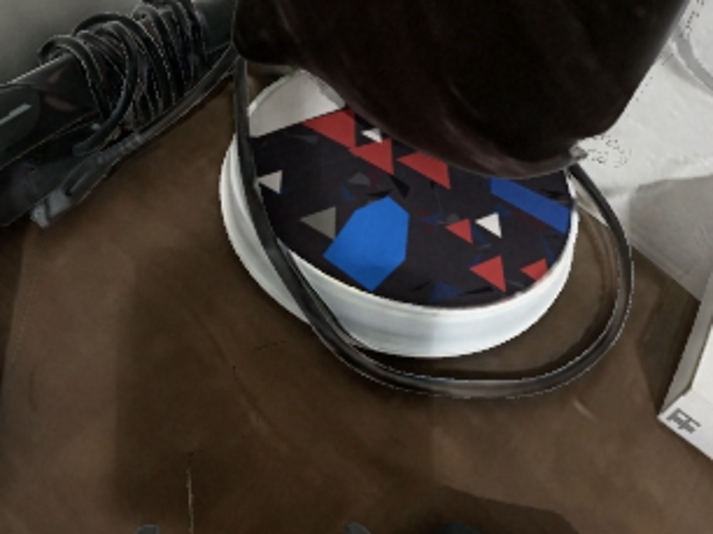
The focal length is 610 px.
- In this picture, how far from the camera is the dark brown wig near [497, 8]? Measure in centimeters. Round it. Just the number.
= 13
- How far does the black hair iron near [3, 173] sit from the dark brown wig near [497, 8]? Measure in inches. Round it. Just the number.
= 7
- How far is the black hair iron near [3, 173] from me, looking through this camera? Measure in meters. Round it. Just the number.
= 0.21
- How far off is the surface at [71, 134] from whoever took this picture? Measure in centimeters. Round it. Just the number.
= 23
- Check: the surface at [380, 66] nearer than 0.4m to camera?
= yep
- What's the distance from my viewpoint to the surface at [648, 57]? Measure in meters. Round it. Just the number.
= 0.14
